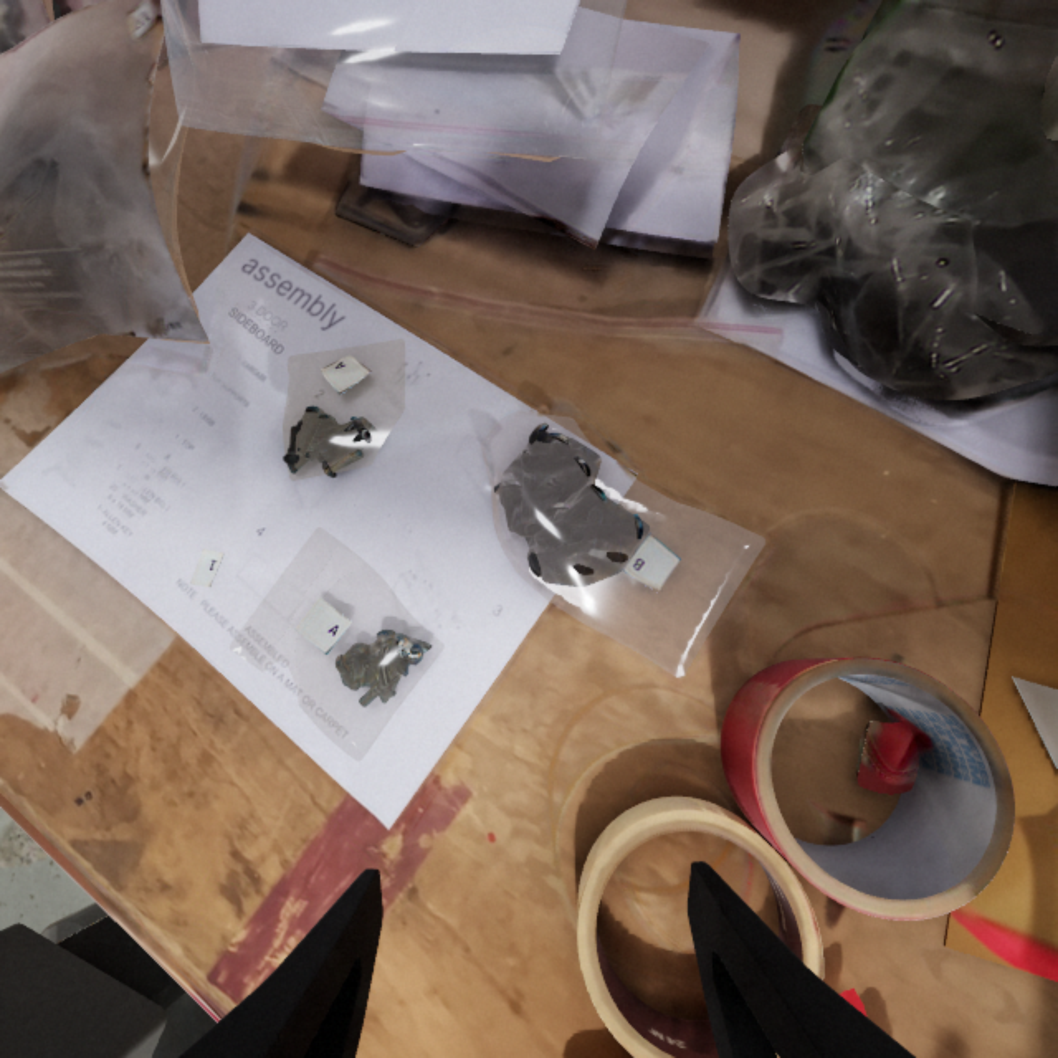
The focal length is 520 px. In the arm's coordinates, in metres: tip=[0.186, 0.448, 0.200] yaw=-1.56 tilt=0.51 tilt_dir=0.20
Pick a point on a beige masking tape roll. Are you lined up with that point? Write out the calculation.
Beige masking tape roll: pixel (657, 1037)
Going straight down, the gripper lands at: (561, 762)
Error right in the picture ≈ 0.038 m
Error up in the picture ≈ -0.096 m
Picture right, in the arm's axes = (cos(yaw), sin(yaw)) = (cos(-1.56), sin(-1.56)) = (0.011, -1.000)
Picture up, in the arm's axes = (-sin(yaw), cos(yaw)) = (1.000, 0.011)
Move = error right × picture right + error up × picture up = 0.038 × (0.011, -1.000) + (-0.096) × (1.000, 0.011) = (-0.096, -0.039) m
Goal = tip + move = (0.186, 0.448) + (-0.096, -0.039) = (0.090, 0.409) m
Length of the move = √((-0.096)² + (-0.039)²) = 0.104 m
Lined up (within 0.02 m)? 0.104 ≥ 0.02, so no
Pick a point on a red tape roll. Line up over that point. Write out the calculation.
Red tape roll: pixel (938, 757)
Going straight down, the gripper lands at: (561, 762)
Error right in the picture ≈ 0.155 m
Error up in the picture ≈ 0.009 m
Picture right, in the arm's axes = (cos(yaw), sin(yaw)) = (cos(-1.56), sin(-1.56)) = (0.011, -1.000)
Picture up, in the arm's axes = (-sin(yaw), cos(yaw)) = (1.000, 0.011)
Move = error right × picture right + error up × picture up = 0.155 × (0.011, -1.000) + 0.009 × (1.000, 0.011) = (0.011, -0.155) m
Goal = tip + move = (0.186, 0.448) + (0.011, -0.155) = (0.197, 0.293) m
Length of the move = √(0.011² + (-0.155)²) = 0.155 m
Lined up to begin with (within 0.02 m)? 0.155 ≥ 0.02, so no
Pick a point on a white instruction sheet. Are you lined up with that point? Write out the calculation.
White instruction sheet: pixel (192, 486)
Going straight down, the gripper lands at: (561, 762)
Error right in the picture ≈ -0.210 m
Error up in the picture ≈ 0.143 m
Picture right, in the arm's axes = (cos(yaw), sin(yaw)) = (cos(-1.56), sin(-1.56)) = (0.011, -1.000)
Picture up, in the arm's axes = (-sin(yaw), cos(yaw)) = (1.000, 0.011)
Move = error right × picture right + error up × picture up = -0.210 × (0.011, -1.000) + 0.143 × (1.000, 0.011) = (0.141, 0.212) m
Goal = tip + move = (0.186, 0.448) + (0.141, 0.212) = (0.327, 0.660) m
Length of the move = √(0.141² + 0.212²) = 0.255 m
Lined up (within 0.02 m)? 0.255 ≥ 0.02, so no
